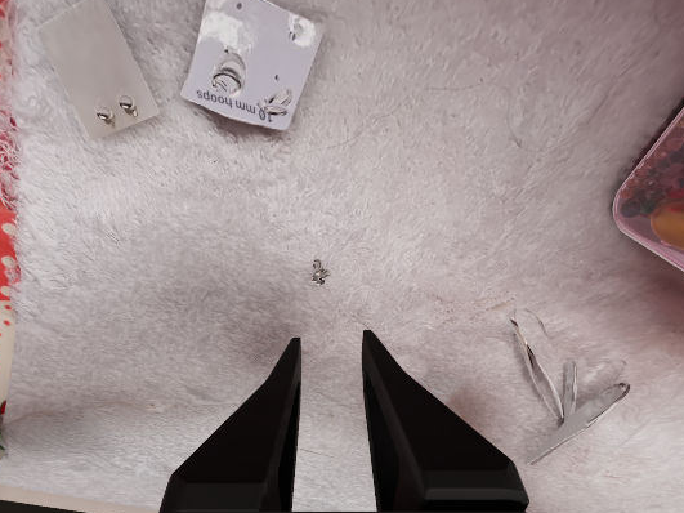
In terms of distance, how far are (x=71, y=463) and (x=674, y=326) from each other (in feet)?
1.209

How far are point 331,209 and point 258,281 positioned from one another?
0.052 meters

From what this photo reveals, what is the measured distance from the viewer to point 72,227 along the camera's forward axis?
0.173 meters

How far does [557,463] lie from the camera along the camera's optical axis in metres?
0.277

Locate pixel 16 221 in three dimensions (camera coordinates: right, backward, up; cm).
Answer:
(-14.7, -17.4, 1.6)

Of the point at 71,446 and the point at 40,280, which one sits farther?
the point at 71,446

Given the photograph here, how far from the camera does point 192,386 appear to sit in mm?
224

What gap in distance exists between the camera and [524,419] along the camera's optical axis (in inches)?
10.14

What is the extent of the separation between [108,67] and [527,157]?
0.164m

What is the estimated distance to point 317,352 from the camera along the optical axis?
8.68 inches

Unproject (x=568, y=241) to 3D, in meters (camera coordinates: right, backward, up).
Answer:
(0.107, -0.197, 0.007)

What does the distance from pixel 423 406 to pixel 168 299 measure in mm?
146

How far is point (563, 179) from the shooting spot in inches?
7.20

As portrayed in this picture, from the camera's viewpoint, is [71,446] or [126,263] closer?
[126,263]

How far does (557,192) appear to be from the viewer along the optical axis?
186 millimetres

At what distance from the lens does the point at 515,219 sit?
0.618ft

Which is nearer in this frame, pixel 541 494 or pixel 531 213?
pixel 531 213
